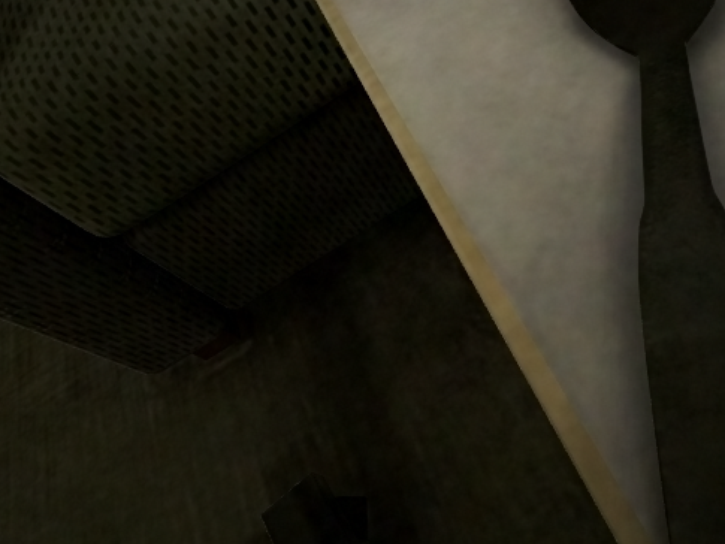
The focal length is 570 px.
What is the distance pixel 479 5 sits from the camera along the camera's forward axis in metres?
0.262

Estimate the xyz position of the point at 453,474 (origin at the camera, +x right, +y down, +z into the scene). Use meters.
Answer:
(0.099, 0.214, 0.608)

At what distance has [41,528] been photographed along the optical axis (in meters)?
0.818

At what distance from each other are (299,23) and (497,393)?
1.380 ft

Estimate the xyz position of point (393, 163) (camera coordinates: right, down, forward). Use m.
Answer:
(0.037, -0.122, 0.639)

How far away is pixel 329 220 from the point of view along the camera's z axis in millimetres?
674

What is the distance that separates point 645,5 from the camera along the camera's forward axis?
0.217 metres

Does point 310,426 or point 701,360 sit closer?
point 701,360

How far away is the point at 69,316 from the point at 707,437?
61.8 centimetres

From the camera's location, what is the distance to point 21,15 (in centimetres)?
48.8

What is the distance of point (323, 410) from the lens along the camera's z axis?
2.335 ft

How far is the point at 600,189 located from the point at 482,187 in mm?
44

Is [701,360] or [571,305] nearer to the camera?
[701,360]

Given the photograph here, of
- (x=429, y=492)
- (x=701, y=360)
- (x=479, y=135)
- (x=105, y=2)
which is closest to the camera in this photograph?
(x=701, y=360)

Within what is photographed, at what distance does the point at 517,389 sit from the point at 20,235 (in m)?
0.493

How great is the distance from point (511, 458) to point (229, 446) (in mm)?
355

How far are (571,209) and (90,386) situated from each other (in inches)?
33.92

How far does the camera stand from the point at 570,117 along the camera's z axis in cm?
21.1

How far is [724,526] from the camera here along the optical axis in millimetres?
121

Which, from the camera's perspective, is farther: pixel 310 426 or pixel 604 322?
pixel 310 426

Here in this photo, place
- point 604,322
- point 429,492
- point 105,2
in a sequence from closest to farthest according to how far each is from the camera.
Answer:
point 604,322 → point 105,2 → point 429,492

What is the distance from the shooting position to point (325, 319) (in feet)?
2.530

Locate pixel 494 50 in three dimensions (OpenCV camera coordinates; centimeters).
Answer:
(5.8, -9.8, 24.4)
